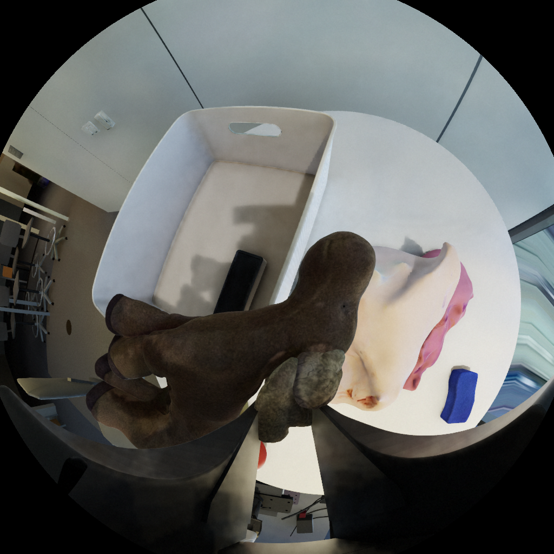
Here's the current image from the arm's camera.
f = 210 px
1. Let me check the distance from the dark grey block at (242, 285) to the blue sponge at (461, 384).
Around 445 mm.
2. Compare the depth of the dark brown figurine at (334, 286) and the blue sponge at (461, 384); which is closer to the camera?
The dark brown figurine.
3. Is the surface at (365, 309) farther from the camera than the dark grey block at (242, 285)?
Nope.
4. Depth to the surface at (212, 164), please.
Around 426 mm.
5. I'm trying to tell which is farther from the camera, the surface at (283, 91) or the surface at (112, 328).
The surface at (283, 91).
